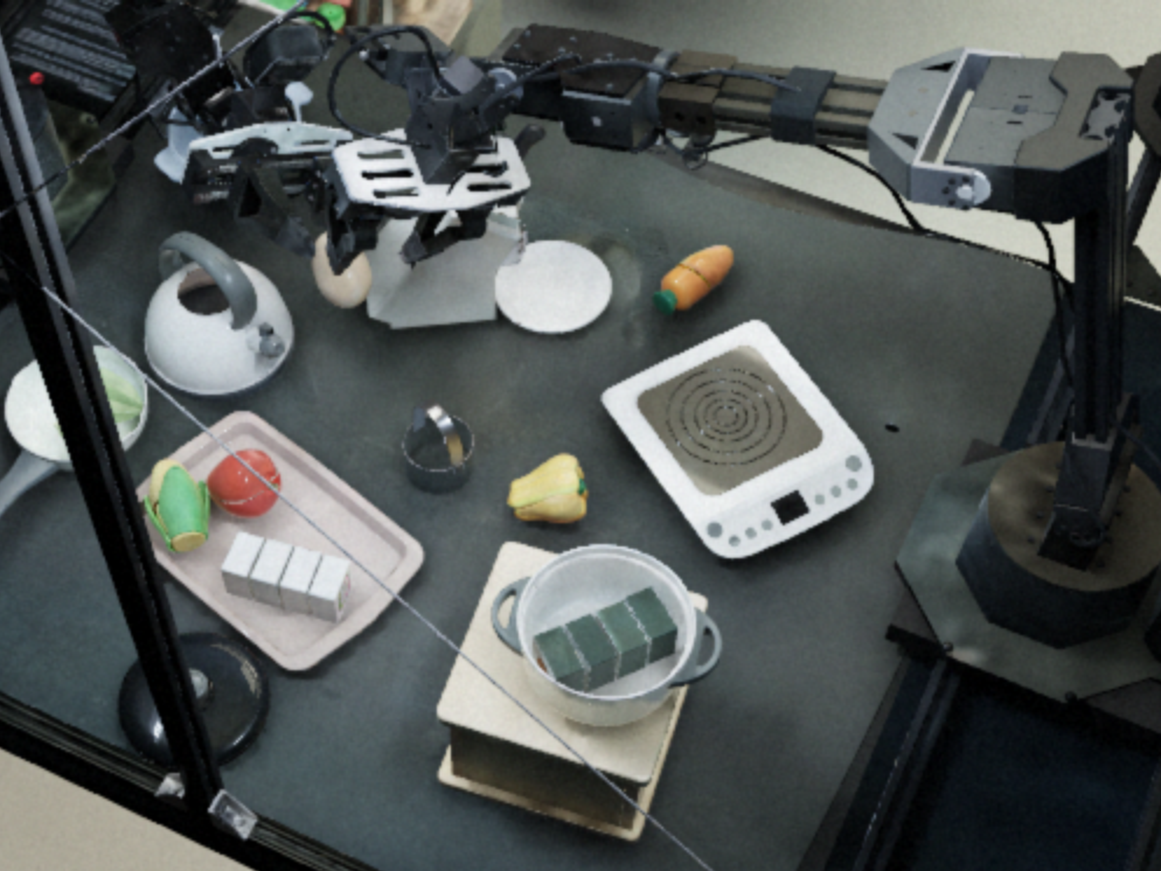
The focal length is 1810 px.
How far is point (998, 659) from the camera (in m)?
1.292
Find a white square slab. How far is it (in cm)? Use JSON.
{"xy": [725, 400], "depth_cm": 143.6}
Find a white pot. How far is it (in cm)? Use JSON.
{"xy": [571, 577], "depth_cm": 123.7}
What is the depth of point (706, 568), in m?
1.397
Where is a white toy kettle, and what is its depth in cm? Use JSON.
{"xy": [232, 344], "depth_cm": 147.3}
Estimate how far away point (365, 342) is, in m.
1.534
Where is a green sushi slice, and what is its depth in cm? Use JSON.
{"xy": [620, 624], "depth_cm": 120.4}
